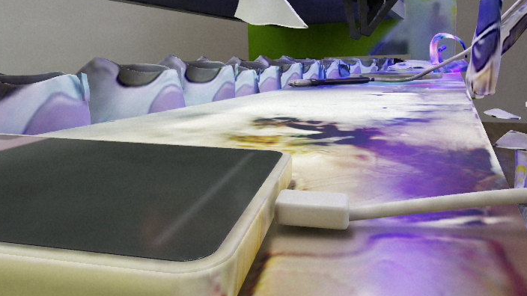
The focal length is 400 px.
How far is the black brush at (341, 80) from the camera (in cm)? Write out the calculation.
Actual size ≈ 13.9 cm
Opposite edges: (287, 83), (374, 79)
Size in the image = √((374 − 287)² + (83 − 79)²) = 87 px
Depth = focal length × actual size ÷ size in the image = 400 × 13.9 ÷ 87 = 63.9 cm
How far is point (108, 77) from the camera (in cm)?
44.8
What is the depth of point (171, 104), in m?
0.469
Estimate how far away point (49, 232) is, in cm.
6.6
